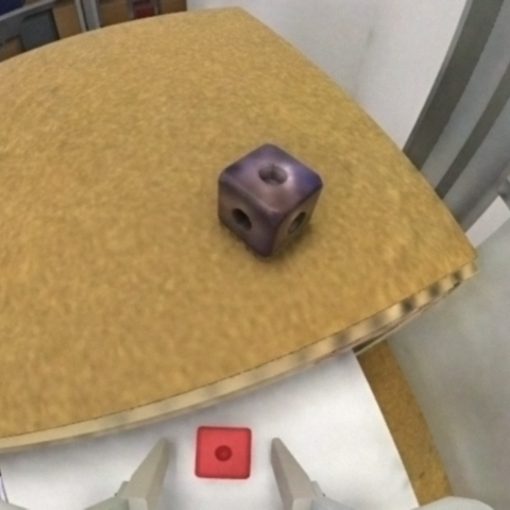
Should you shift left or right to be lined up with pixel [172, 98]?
left
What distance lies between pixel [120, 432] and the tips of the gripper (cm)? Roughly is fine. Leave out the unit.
7
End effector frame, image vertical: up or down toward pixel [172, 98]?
up
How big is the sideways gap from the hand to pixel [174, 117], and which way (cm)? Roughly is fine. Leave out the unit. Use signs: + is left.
3
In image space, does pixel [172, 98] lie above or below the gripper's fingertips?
above
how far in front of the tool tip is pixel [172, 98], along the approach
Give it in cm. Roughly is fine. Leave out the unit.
2
